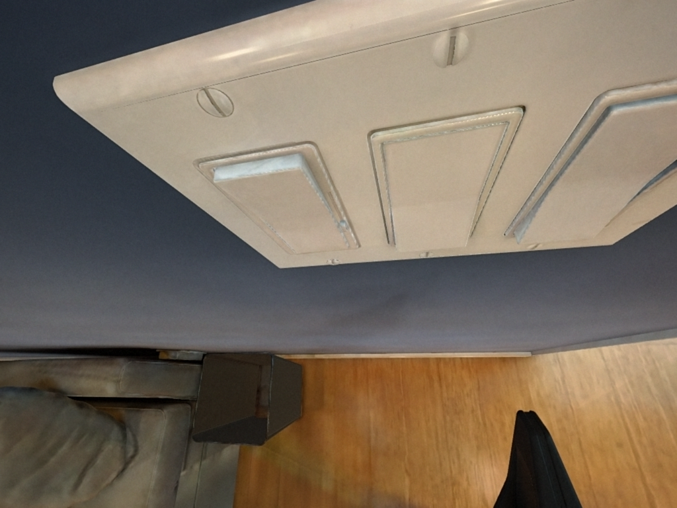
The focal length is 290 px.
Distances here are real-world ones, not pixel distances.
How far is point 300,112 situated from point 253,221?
54 millimetres

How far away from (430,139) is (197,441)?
112.1 centimetres

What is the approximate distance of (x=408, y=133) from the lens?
0.214ft

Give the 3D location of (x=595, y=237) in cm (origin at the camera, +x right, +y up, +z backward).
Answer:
(10.5, 0.7, -11.6)

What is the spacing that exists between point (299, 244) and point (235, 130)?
0.204ft

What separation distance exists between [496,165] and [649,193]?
0.181 ft

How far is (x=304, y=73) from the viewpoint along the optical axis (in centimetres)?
5.3

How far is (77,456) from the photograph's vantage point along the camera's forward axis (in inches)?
28.22

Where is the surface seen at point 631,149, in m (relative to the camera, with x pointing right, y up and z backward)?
(0.070, 0.025, -0.068)

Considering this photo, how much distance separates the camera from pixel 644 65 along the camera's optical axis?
0.051 m

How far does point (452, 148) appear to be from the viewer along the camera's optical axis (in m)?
0.070

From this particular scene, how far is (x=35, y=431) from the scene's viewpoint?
26.35 inches

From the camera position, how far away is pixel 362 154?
0.073 m

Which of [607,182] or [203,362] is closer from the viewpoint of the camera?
[607,182]

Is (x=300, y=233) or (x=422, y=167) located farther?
(x=300, y=233)

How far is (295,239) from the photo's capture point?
119 mm

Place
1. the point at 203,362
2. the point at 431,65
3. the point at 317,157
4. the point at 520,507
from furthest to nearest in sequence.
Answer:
the point at 203,362
the point at 520,507
the point at 317,157
the point at 431,65
